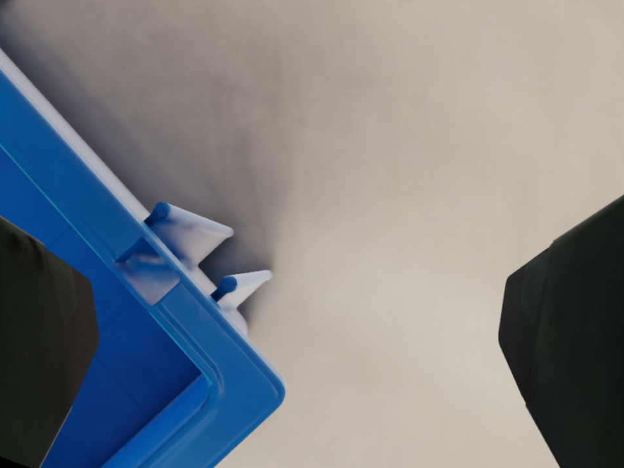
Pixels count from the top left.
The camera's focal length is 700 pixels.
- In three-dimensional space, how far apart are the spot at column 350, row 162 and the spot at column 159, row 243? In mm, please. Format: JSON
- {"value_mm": 121}
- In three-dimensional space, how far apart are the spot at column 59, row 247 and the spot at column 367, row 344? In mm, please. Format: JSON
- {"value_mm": 111}
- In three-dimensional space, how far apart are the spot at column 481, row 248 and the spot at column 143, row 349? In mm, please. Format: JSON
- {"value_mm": 120}
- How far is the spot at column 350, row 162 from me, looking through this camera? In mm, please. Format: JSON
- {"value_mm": 242}
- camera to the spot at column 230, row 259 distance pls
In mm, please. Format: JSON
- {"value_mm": 241}
